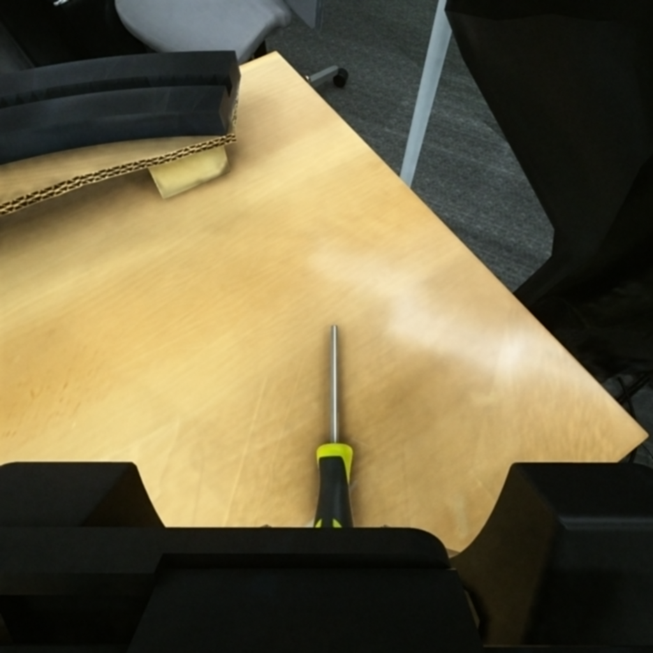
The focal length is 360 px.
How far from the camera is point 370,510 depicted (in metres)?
0.205

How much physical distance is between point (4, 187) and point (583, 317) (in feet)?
4.349

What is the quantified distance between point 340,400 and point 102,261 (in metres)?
0.211

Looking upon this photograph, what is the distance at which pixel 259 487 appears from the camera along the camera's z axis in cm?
21.2

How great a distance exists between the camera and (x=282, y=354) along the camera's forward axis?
244 mm

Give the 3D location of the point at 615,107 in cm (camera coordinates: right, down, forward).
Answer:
(40.9, -31.0, 51.3)

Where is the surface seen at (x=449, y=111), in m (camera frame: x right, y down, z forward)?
(0.540, -0.943, 1.595)

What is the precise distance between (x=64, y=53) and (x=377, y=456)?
70.58 inches

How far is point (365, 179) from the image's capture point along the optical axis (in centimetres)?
30.2

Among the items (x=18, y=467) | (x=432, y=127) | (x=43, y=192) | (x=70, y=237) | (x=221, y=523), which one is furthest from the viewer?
(x=432, y=127)

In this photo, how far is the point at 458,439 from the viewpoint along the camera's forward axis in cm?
21.9

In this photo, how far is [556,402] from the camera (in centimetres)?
22.6

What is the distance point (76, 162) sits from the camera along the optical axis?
0.814 feet

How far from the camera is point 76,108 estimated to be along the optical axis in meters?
0.242

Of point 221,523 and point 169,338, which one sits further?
point 169,338

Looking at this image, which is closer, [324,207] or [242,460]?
[242,460]

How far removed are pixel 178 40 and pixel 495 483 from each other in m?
1.339

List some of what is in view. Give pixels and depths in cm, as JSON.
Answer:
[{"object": "curved black strip", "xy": [118, 128], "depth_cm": 24.7}]
